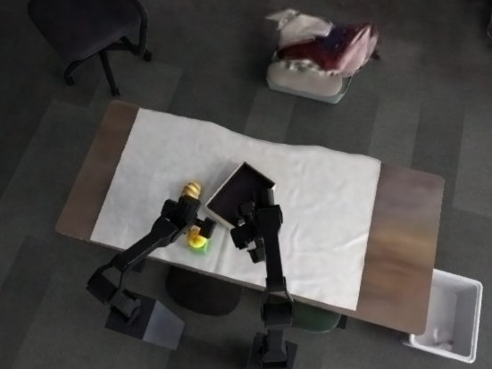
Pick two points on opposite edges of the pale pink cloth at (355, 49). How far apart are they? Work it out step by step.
Real size ≈ 15.2 cm
Edge pixels: (348, 44), (368, 58)
Apparent size = √((368 - 348)² + (58 - 44)²) = 24 px
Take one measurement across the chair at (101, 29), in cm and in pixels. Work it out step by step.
Real size ≈ 53.1 cm
Edge pixels: (58, 54), (143, 7)
Apparent size = √((143 - 58)² + (54 - 7)²) = 97 px
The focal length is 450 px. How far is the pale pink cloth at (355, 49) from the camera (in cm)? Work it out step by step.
Distance from the camera = focal length · real size / apparent size = 450 · 15.2 / 24 = 285.0 cm
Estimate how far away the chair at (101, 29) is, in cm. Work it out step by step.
Distance from the camera = focal length · real size / apparent size = 450 · 53.1 / 97 = 246.3 cm
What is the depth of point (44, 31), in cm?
246.1
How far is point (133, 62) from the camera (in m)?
2.94
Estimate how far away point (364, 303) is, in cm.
157.7
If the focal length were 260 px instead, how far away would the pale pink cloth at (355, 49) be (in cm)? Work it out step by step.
Distance from the camera = focal length · real size / apparent size = 260 · 15.2 / 24 = 164.7 cm
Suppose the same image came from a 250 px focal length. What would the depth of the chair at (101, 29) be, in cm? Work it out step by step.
Distance from the camera = focal length · real size / apparent size = 250 · 53.1 / 97 = 136.9 cm
